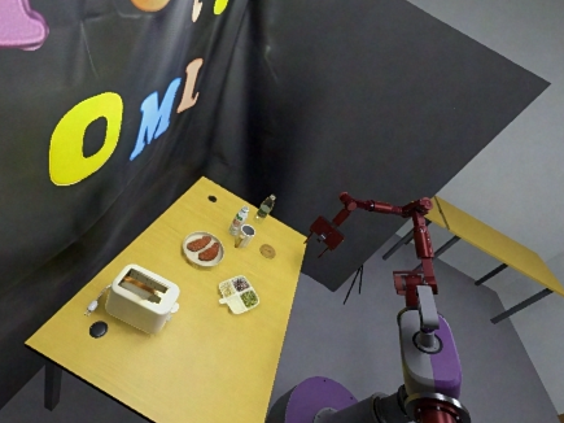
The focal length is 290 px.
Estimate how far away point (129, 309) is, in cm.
101.1
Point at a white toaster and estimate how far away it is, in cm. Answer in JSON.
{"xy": [154, 317], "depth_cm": 99.9}
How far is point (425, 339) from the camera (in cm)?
96.7
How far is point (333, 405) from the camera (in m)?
1.60
